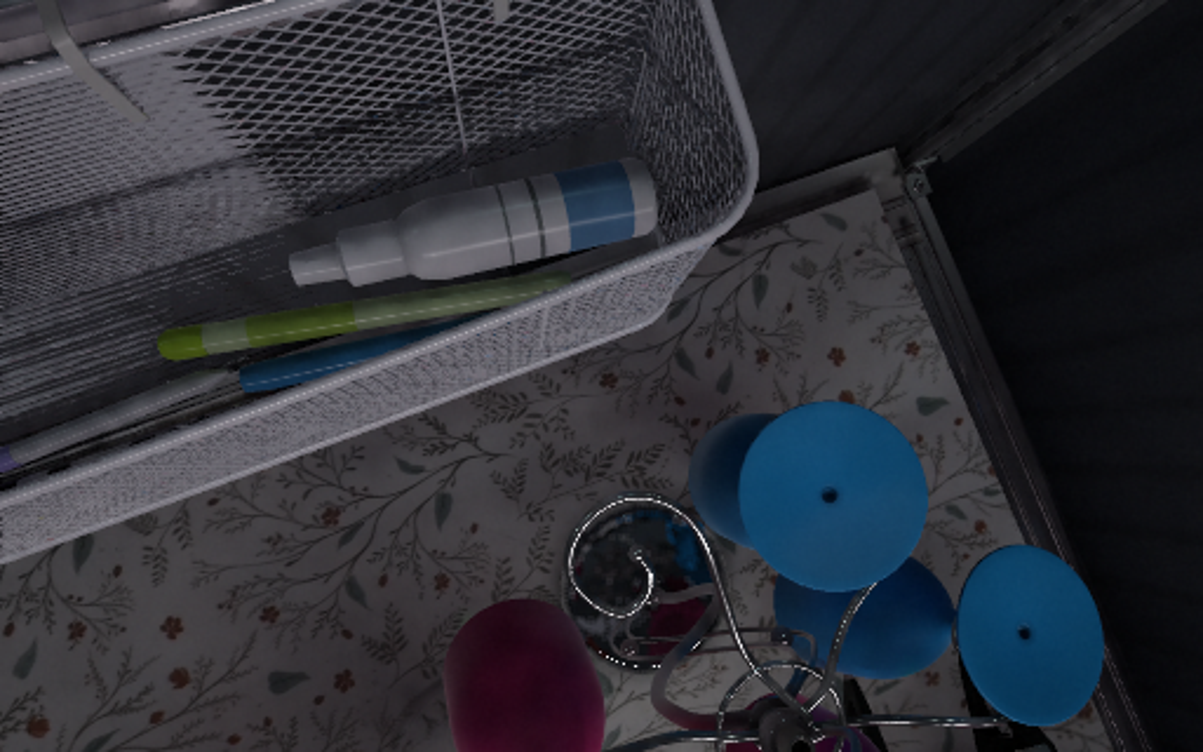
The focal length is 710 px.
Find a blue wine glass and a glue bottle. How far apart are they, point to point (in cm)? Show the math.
Blue wine glass: pixel (802, 506), depth: about 28.7 cm
Glue bottle: pixel (619, 203), depth: about 24.6 cm
Gap in the image plane: about 13.6 cm
Depth gap = 28.7 - 24.6 = 4.1 cm
Straight-line distance = sqrt(gap in the image plane^2 + depth gap^2) = sqrt(13.6^2 + 4.1^2) = 14.2 cm
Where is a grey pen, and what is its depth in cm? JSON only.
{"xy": [69, 433], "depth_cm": 23.5}
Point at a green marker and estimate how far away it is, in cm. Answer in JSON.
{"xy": [252, 337], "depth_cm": 24.2}
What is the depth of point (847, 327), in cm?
65.9
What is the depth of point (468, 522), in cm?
60.1
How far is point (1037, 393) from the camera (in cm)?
68.8
